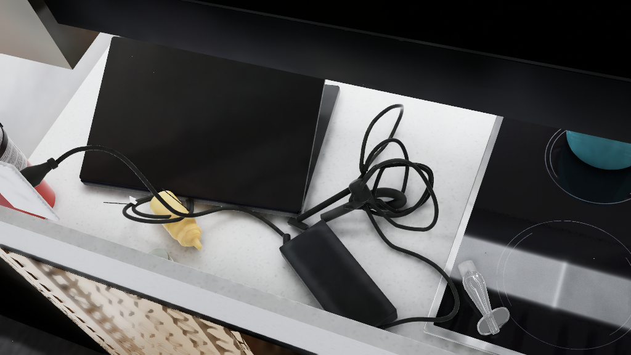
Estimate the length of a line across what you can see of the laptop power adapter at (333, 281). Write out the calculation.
Actual size ≈ 7.4 cm
Edge pixels: (313, 299), (358, 262)
Apparent size = √((358 - 313)² + (299 - 262)²) = 58 px
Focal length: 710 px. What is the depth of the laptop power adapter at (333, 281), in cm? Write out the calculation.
Distance from the camera = focal length × actual size / apparent size = 710 × 7.4 / 58 = 90.6 cm
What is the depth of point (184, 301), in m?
0.94
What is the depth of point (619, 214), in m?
0.93
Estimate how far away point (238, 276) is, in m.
0.97
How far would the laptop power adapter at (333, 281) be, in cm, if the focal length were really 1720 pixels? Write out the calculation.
Distance from the camera = focal length × actual size / apparent size = 1720 × 7.4 / 58 = 219.4 cm
